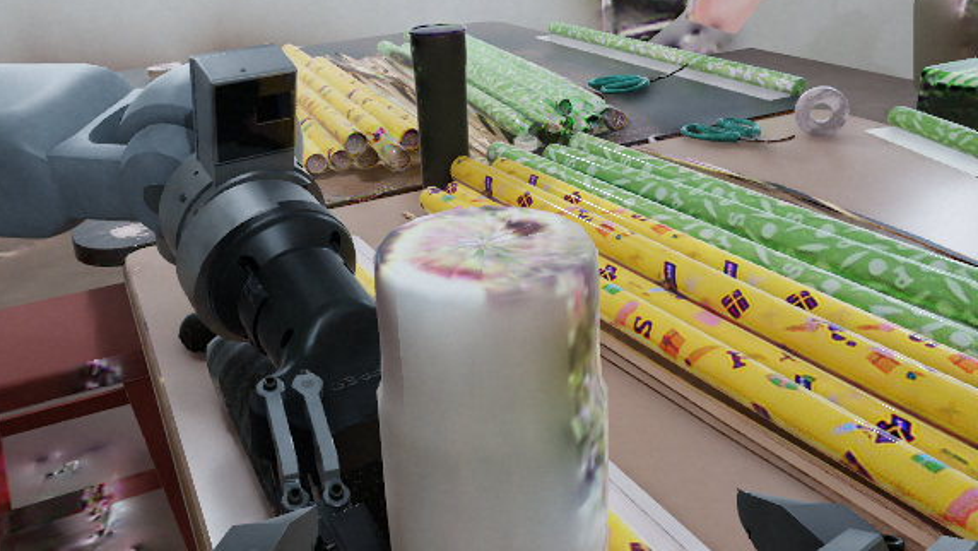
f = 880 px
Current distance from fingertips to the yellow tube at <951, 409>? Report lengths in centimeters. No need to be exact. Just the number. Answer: 37
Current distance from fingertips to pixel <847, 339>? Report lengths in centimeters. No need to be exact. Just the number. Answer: 40
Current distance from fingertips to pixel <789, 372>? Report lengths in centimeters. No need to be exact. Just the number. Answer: 40
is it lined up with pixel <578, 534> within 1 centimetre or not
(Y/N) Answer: N.
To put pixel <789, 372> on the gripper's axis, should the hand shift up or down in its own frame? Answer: down
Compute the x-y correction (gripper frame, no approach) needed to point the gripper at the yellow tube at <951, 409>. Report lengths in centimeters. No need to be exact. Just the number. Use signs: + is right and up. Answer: (26, -4)
